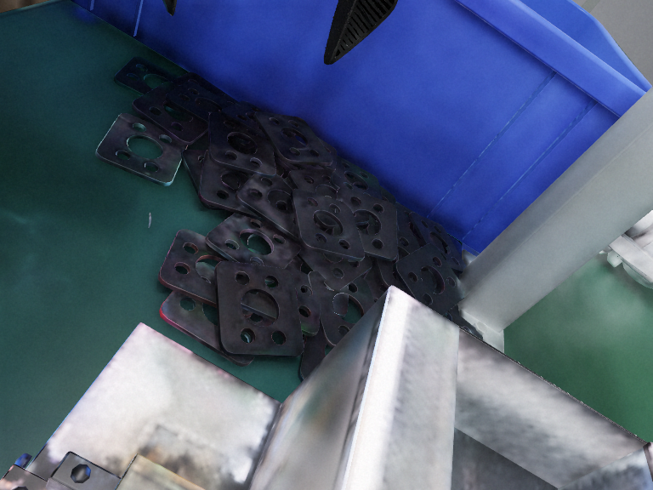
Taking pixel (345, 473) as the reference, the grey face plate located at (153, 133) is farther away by 27.8 cm.
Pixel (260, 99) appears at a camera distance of 45.7 cm.
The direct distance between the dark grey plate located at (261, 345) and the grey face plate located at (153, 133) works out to 18.5 cm.
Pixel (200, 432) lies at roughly 16.2 cm from the camera.
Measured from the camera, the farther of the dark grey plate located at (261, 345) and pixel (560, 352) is pixel (560, 352).
